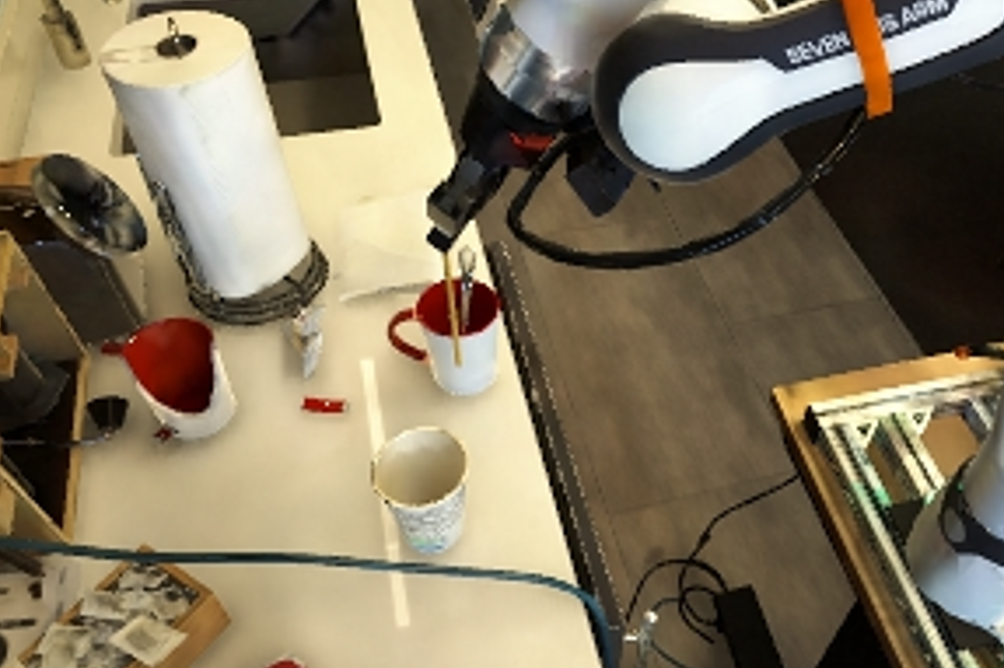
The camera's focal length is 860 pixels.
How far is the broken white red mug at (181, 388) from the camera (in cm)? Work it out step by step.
Actual span ≈ 13.0 cm
Edges: (156, 322), (201, 437)
Span in the image = sqrt((201 - 156)^2 + (437 - 322)^2) = 123 px
Distance from the camera = focal length * actual span / span in the image = 860 * 13.0 / 123 = 90.9 cm
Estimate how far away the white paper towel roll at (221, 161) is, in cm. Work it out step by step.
Actual span ≈ 30.7 cm
Edges: (158, 14), (274, 282)
Span in the image = sqrt((274 - 158)^2 + (282 - 14)^2) = 292 px
Distance from the camera = focal length * actual span / span in the image = 860 * 30.7 / 292 = 90.4 cm
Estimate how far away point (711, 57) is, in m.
0.463
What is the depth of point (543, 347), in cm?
218.6
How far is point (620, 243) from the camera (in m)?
2.465
